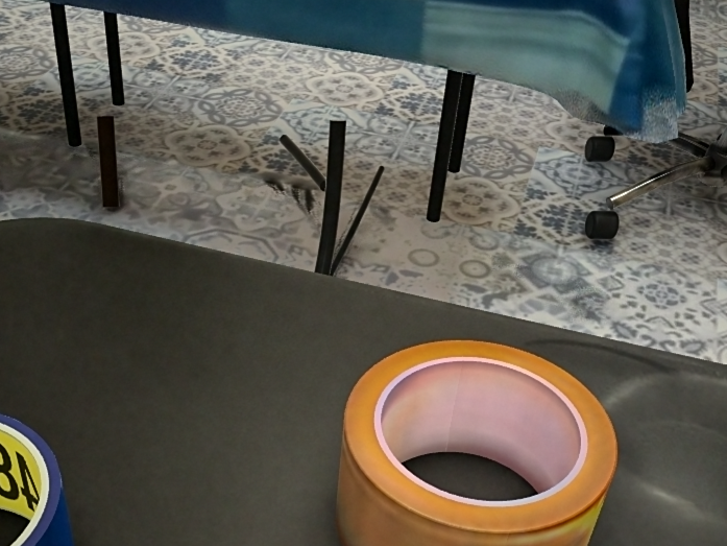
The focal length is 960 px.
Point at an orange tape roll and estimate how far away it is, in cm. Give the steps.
Location: (435, 542)
Edge pixels: (342, 438), (595, 522)
Size in the image = √((595 - 342)² + (522 - 438)²) = 267 px
Physical size ≈ 9.5 cm
Depth = focal length × physical size / size in the image = 960 × 9.5 / 267 = 34.2 cm
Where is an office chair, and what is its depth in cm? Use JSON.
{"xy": [704, 168], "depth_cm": 187.3}
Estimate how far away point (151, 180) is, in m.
1.96
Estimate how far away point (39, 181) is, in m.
1.93
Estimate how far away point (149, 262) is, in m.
0.52
